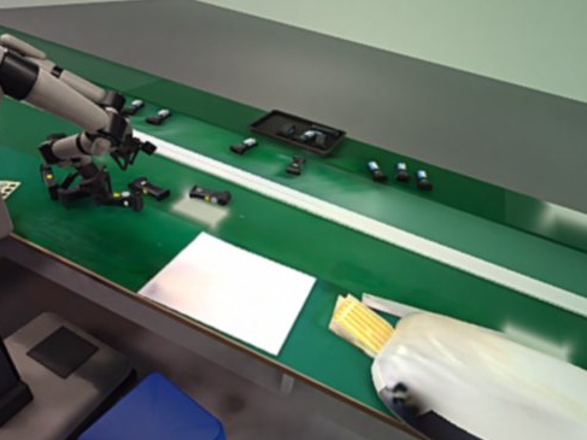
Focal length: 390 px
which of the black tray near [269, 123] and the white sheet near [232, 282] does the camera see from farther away black tray
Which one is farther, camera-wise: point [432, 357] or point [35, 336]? point [35, 336]
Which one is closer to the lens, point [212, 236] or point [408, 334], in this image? point [408, 334]
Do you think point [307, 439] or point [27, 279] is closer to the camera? point [307, 439]
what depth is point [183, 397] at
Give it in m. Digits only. 1.17
